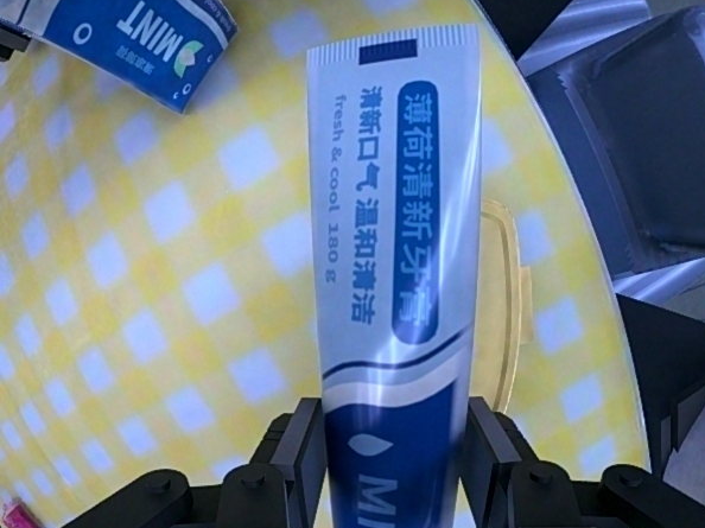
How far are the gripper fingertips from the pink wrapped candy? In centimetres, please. 42.7 centimetres
